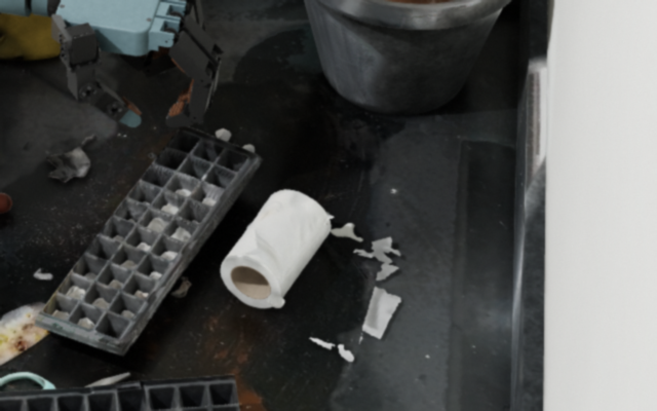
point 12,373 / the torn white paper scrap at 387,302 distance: 0.4 meters.
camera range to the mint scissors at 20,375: 2.1 meters.
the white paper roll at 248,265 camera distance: 2.1 meters.
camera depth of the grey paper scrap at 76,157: 2.3 meters.
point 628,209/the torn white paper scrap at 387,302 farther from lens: The torn white paper scrap at 387,302.
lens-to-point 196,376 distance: 2.1 meters.
